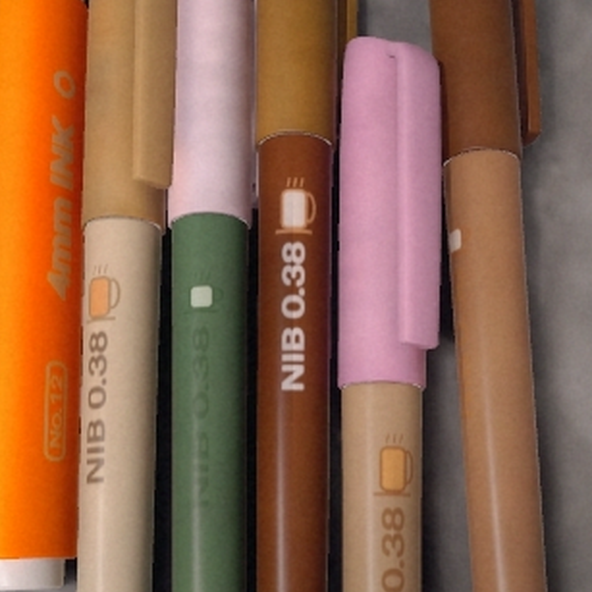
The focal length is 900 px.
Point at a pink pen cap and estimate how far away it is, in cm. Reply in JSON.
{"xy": [409, 170], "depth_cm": 13.4}
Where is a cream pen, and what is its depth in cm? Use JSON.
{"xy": [108, 272], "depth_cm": 13.8}
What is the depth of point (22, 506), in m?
0.128
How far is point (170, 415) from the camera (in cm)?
14.5
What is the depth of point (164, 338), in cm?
14.8
